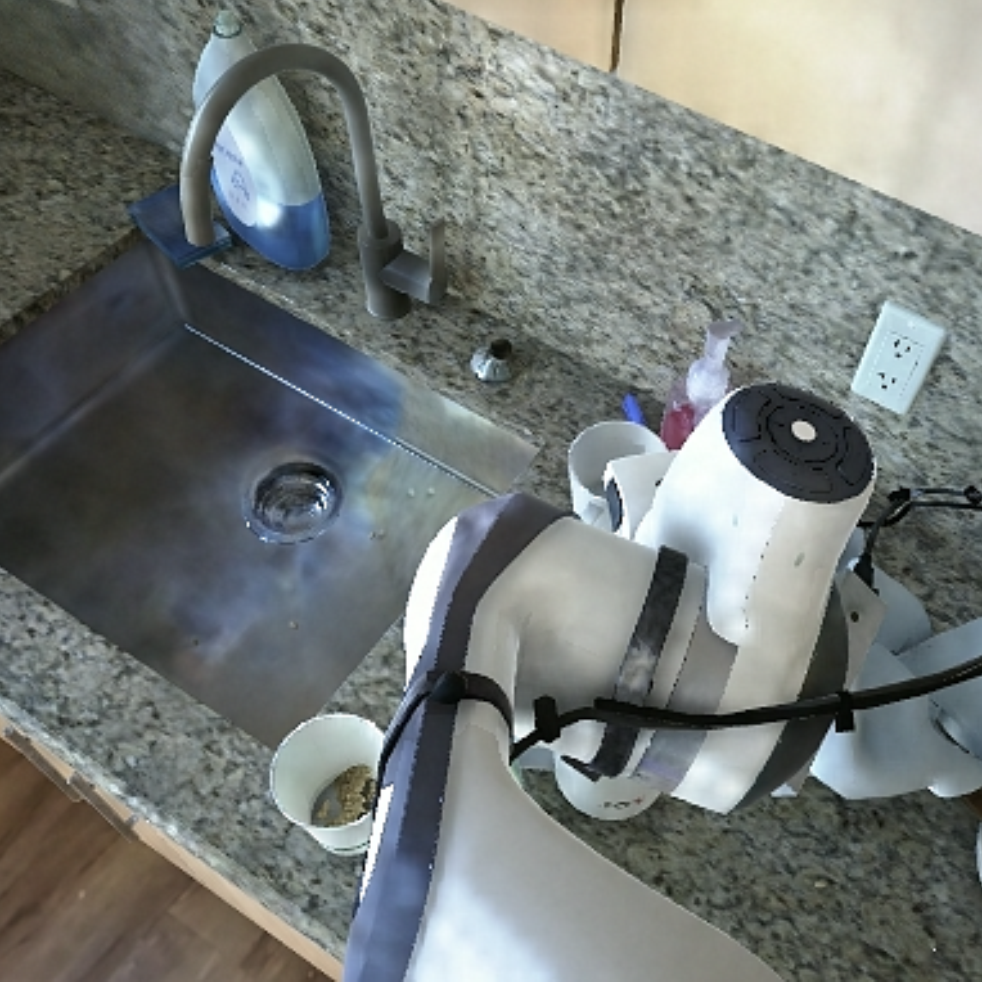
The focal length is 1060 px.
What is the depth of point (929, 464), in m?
0.98
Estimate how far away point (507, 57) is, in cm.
90.8
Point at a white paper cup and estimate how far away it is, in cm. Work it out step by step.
Position in the image: (312, 785)
Edges: (316, 837), (333, 715)
Apparent span = √((333 − 316)² + (837 − 715)²) = 123 px
True span ≈ 8.8 cm
Depth = focal length × true span ÷ apparent span = 1060 × 8.8 ÷ 123 = 75.8 cm
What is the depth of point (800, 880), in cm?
85.8
